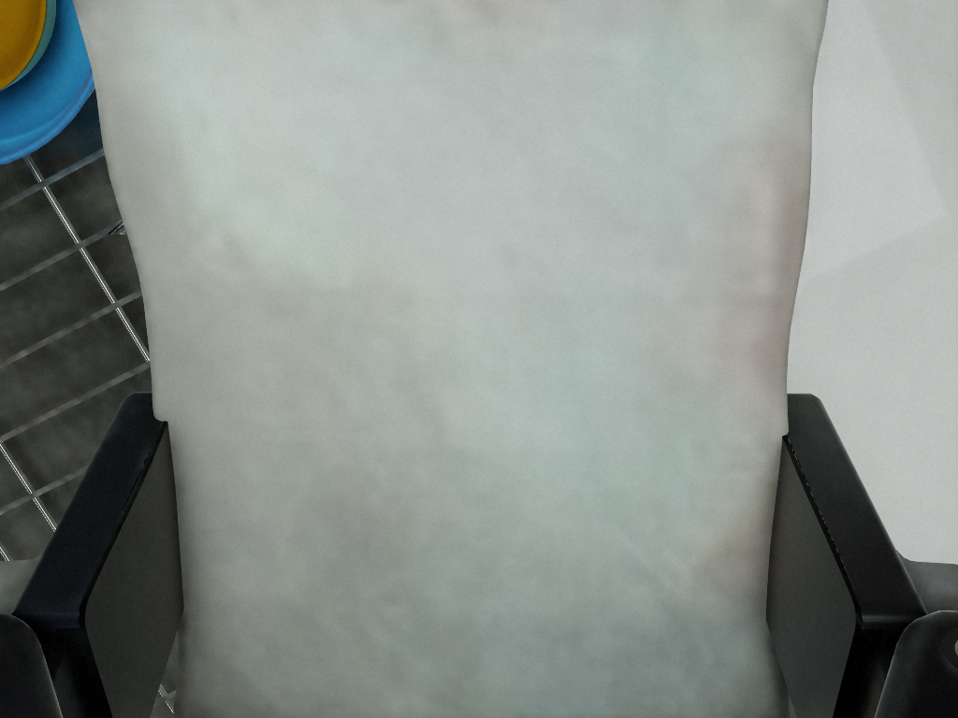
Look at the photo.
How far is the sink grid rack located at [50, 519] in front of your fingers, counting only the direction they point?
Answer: roughly 236 mm
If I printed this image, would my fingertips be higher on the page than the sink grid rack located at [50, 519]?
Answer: yes
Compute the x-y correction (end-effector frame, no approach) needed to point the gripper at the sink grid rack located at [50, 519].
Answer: 183 mm left, 217 mm down
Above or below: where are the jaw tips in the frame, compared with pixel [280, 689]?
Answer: above
